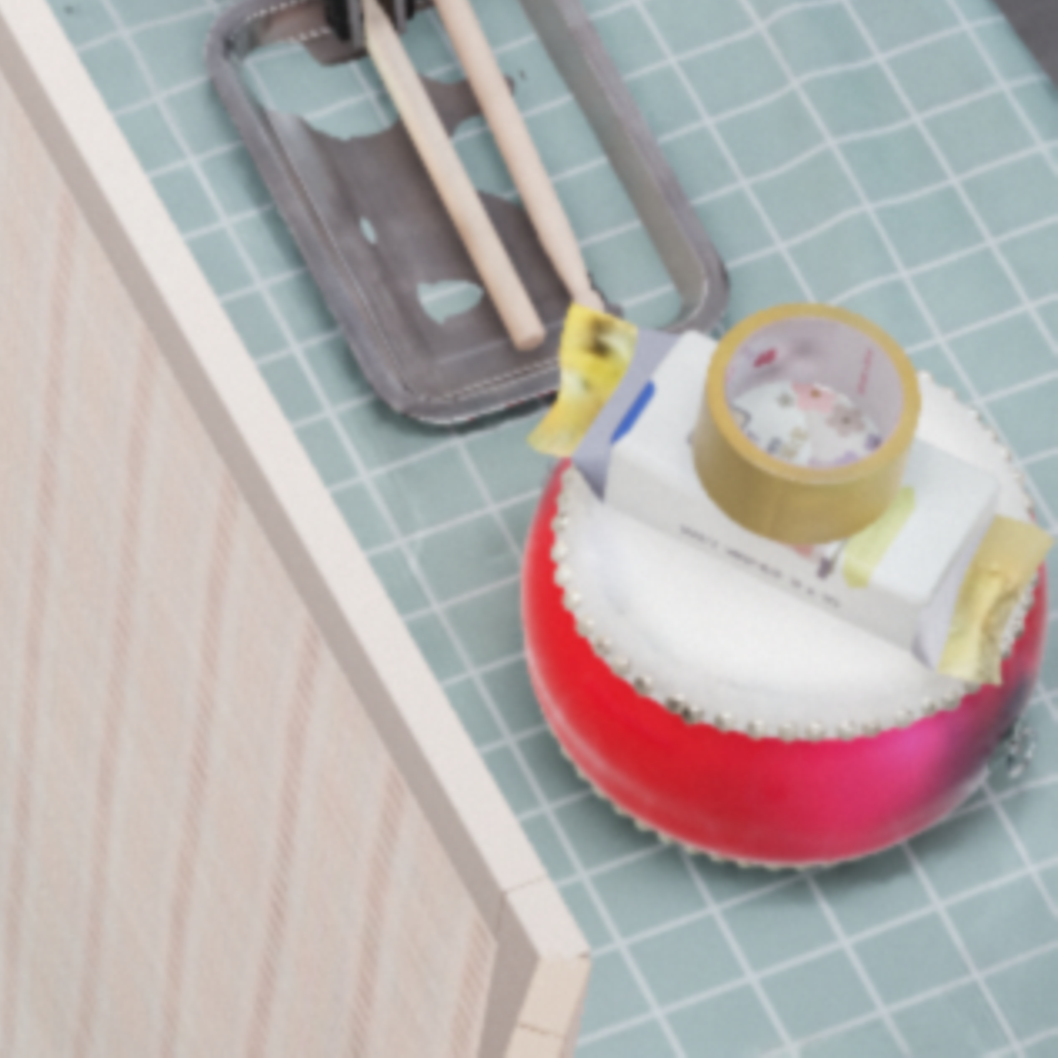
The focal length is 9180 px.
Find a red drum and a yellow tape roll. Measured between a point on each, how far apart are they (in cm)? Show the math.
Red drum: at (712, 702), depth ≈ 409.9 cm
Yellow tape roll: at (839, 358), depth ≈ 410.4 cm
Offset in the image plane ≈ 16.4 cm
Depth offset = 410.4 - 409.9 = 0.5 cm
Straight-line distance = √(offset in the image plane² + depth offset²) = √(16.4² + 0.5²) = 16.4 cm
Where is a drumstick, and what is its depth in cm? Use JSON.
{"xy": [518, 138], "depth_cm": 438.6}
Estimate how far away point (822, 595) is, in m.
4.105
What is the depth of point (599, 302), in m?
4.347
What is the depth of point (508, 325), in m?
4.340
